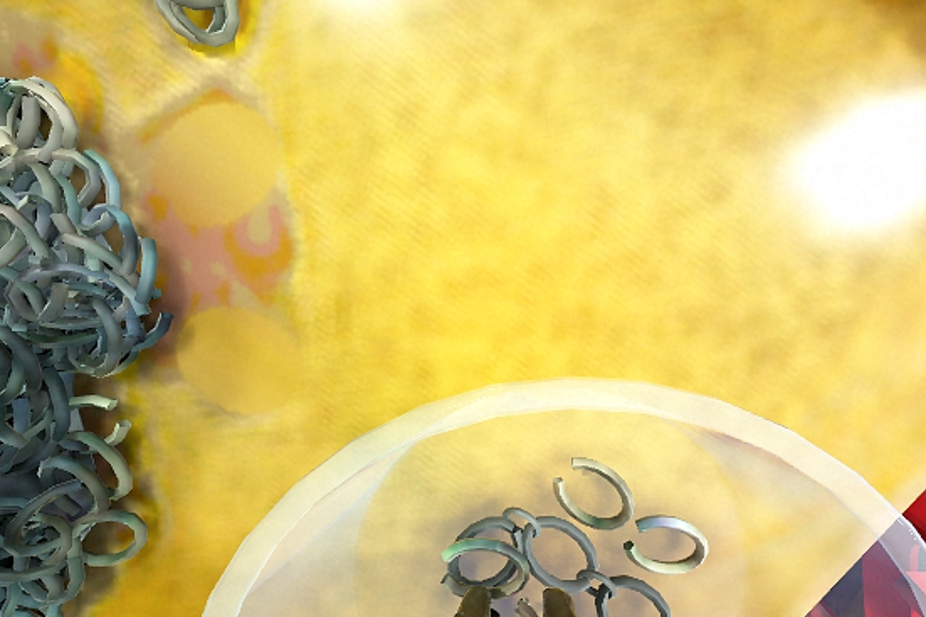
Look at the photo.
How far must I translate sideways so my jaws align with the linked grey metal rings at (573, 532)? Reply in plain English.

It comes to 12 millimeters to the right.

Relative to the gripper, how far over to the left or right is the open metal ring at (656, 518)? Reply in plain English.

Best guess: 30 millimeters to the right.

What is the remaining forward travel for the fingers to reach the open metal ring at (656, 518)? Reply in plain English.

11 millimeters in the pointing direction.

What vertical offset, in the gripper frame, lies between the linked grey metal rings at (573, 532) and the gripper's approach axis? Reply in plain English.

9 millimeters up in the tool frame.

How far away does the linked grey metal rings at (573, 532) sit from the point where this was shot? Reply in plain English.

Looks like 96 millimeters.

